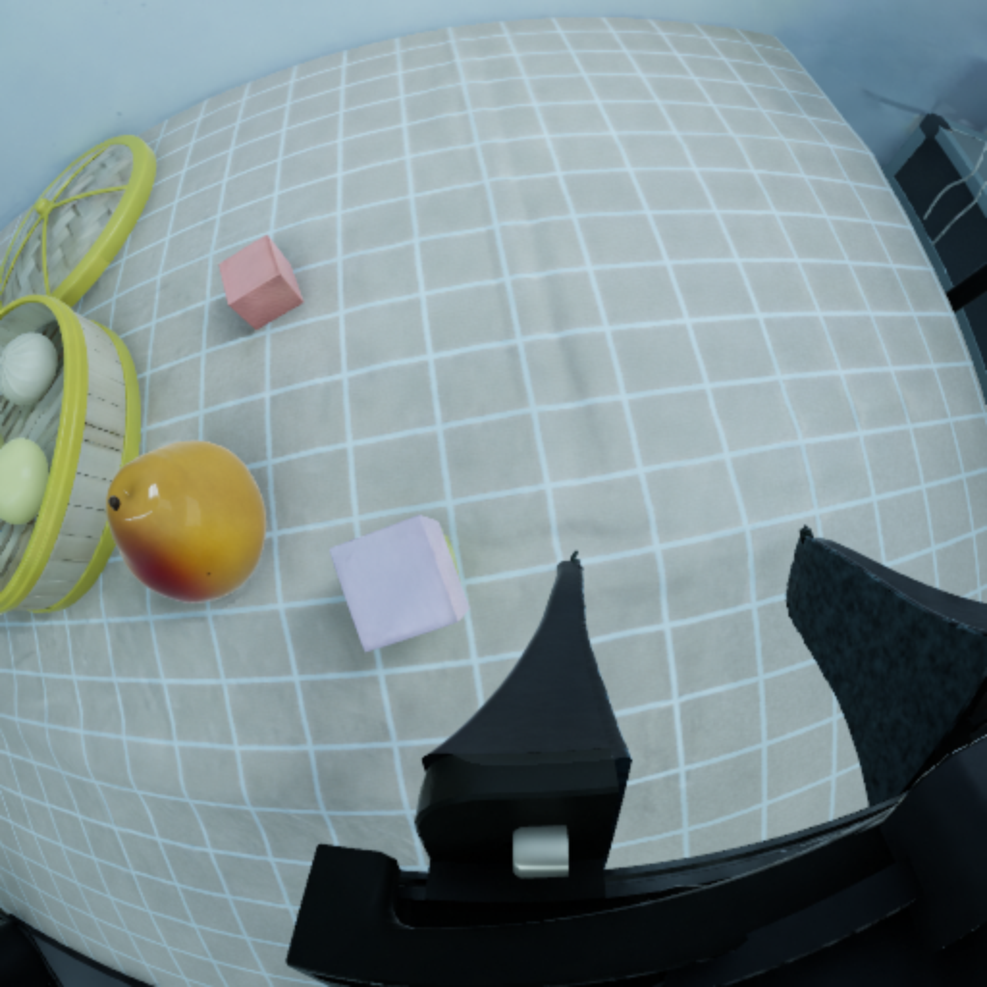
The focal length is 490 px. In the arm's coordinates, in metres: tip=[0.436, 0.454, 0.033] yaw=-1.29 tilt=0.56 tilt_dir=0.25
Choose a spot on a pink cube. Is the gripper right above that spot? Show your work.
Pink cube: pixel (268, 278)
Going straight down, the gripper lands at: (614, 568)
Offset right in the picture ≈ -0.167 m
Offset up in the picture ≈ 0.157 m
Picture right, in the arm's axes = (cos(yaw), sin(yaw)) = (cos(-1.29), sin(-1.29)) = (0.277, -0.961)
Picture up, in the arm's axes = (-sin(yaw), cos(yaw)) = (0.961, 0.277)
Move = offset right × picture right + offset up × picture up = -0.167 × (0.277, -0.961) + 0.157 × (0.961, 0.277) = (0.105, 0.204) m
New position = tip + move = (0.436, 0.454) + (0.105, 0.204) = (0.541, 0.658) m
Length of the move = √(0.105² + 0.204²) = 0.229 m
Lined up (within 0.02 m)? 0.229 ≥ 0.02, so no
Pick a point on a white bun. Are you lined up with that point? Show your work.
White bun: pixel (26, 384)
Going straight down, the gripper lands at: (614, 568)
Offset right in the picture ≈ -0.360 m
Offset up in the picture ≈ 0.125 m
Picture right, in the arm's axes = (cos(yaw), sin(yaw)) = (cos(-1.29), sin(-1.29)) = (0.277, -0.961)
Picture up, in the arm's axes = (-sin(yaw), cos(yaw)) = (0.961, 0.277)
Move = offset right × picture right + offset up × picture up = -0.360 × (0.277, -0.961) + 0.125 × (0.961, 0.277) = (0.020, 0.381) m
New position = tip + move = (0.436, 0.454) + (0.020, 0.381) = (0.456, 0.835) m
Length of the move = √(0.020² + 0.381²) = 0.382 m
Lined up (within 0.02 m)? 0.382 ≥ 0.02, so no
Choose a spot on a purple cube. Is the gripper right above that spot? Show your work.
Purple cube: pixel (394, 598)
Going straight down, the gripper lands at: (614, 568)
Offset right in the picture ≈ -0.088 m
Offset up in the picture ≈ -0.004 m
Picture right, in the arm's axes = (cos(yaw), sin(yaw)) = (cos(-1.29), sin(-1.29)) = (0.277, -0.961)
Picture up, in the arm's axes = (-sin(yaw), cos(yaw)) = (0.961, 0.277)
Move = offset right × picture right + offset up × picture up = -0.088 × (0.277, -0.961) + (-0.004) × (0.961, 0.277) = (-0.028, 0.083) m
New position = tip + move = (0.436, 0.454) + (-0.028, 0.083) = (0.408, 0.537) m
Length of the move = √((-0.028)² + 0.083²) = 0.088 m
Lined up (within 0.02 m)? 0.088 ≥ 0.02, so no
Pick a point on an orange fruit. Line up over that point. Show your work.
Orange fruit: pixel (199, 494)
Going straight down, the gripper lands at: (614, 568)
Offset right in the picture ≈ -0.175 m
Offset up in the picture ≈ 0.038 m
Picture right, in the arm's axes = (cos(yaw), sin(yaw)) = (cos(-1.29), sin(-1.29)) = (0.277, -0.961)
Picture up, in the arm's axes = (-sin(yaw), cos(yaw)) = (0.961, 0.277)
Move = offset right × picture right + offset up × picture up = -0.175 × (0.277, -0.961) + 0.038 × (0.961, 0.277) = (-0.012, 0.179) m
New position = tip + move = (0.436, 0.454) + (-0.012, 0.179) = (0.424, 0.633) m
Length of the move = √((-0.012)² + 0.179²) = 0.179 m
Lined up to begin with (within 0.02 m)? 0.179 ≥ 0.02, so no
